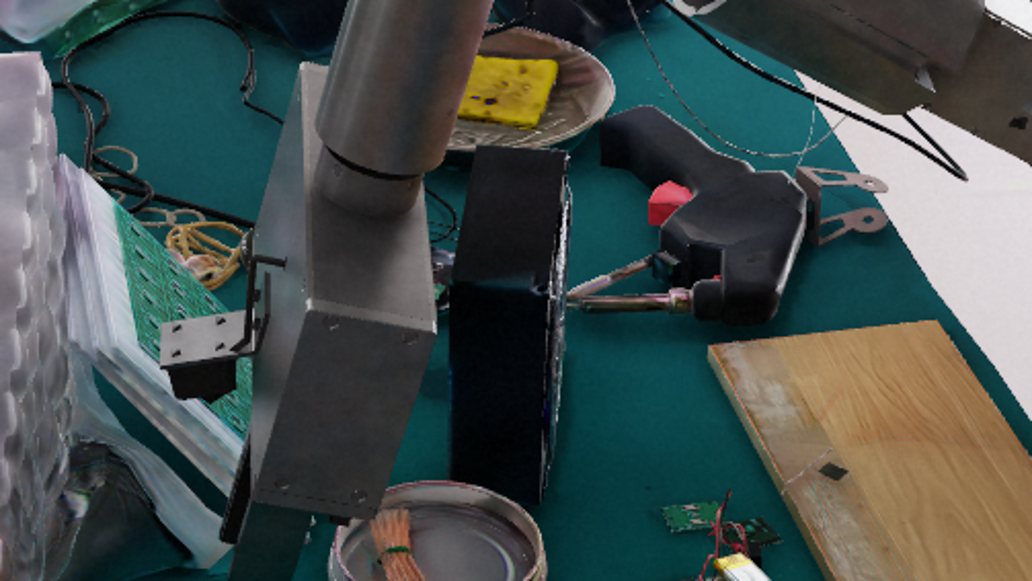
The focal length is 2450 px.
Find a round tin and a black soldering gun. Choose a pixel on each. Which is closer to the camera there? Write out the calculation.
Round tin: at (489, 545), depth: about 105.2 cm
Black soldering gun: at (712, 235), depth: about 122.2 cm
Compare the depths: 105.2 < 122.2
Closer to the camera: round tin
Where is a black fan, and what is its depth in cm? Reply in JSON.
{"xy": [518, 397], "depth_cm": 104.5}
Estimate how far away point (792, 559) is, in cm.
106.3
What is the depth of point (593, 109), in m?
1.36
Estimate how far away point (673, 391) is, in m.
1.16
